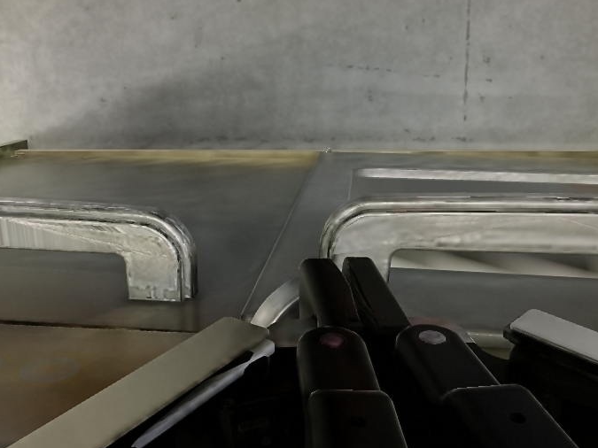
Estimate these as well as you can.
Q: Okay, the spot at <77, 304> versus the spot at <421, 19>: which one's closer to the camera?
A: the spot at <77, 304>
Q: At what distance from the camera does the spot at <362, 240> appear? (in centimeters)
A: 26.1 centimeters
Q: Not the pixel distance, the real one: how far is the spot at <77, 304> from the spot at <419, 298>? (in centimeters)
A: 13.0 centimeters
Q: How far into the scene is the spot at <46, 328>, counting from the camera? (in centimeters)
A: 24.3 centimeters
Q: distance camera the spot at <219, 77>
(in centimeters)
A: 68.7 centimeters
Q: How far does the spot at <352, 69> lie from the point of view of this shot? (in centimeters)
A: 67.4 centimeters
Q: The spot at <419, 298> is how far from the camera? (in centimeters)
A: 26.2 centimeters
